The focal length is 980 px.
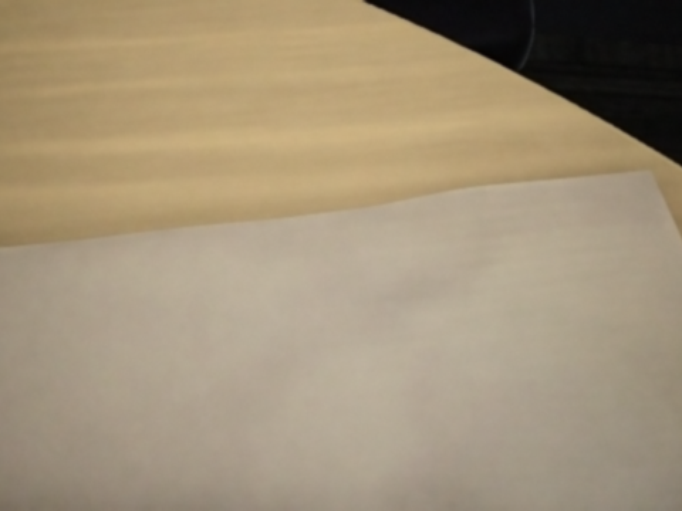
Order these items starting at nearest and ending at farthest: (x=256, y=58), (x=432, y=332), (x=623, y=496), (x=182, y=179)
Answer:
(x=623, y=496), (x=432, y=332), (x=182, y=179), (x=256, y=58)

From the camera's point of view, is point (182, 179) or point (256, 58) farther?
point (256, 58)

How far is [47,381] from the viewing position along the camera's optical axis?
0.600ft

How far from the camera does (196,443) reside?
17.7 centimetres

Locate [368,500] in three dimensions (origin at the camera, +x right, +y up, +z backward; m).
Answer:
(0.005, -0.043, -0.172)

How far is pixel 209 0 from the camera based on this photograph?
9.69 inches

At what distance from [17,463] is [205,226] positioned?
60mm

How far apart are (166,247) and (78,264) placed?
18 millimetres

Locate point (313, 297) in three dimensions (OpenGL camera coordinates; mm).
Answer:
(-6, -8, -195)

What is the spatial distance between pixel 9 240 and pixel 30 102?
0.039m

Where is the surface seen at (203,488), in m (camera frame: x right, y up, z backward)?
(-0.024, -0.041, -0.172)

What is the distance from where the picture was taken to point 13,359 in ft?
0.605

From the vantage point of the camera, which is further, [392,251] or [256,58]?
[256,58]

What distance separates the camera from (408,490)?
0.172 m

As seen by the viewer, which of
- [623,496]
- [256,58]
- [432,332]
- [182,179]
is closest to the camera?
[623,496]

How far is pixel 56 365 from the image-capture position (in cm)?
18.5

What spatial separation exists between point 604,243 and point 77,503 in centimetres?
11.3

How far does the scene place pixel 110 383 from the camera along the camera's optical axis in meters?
0.183

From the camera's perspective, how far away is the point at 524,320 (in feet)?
0.622

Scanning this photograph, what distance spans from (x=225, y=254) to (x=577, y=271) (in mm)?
71

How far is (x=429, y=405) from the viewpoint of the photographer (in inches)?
7.10

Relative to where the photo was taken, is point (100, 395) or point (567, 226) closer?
point (100, 395)

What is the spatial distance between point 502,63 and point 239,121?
393 millimetres
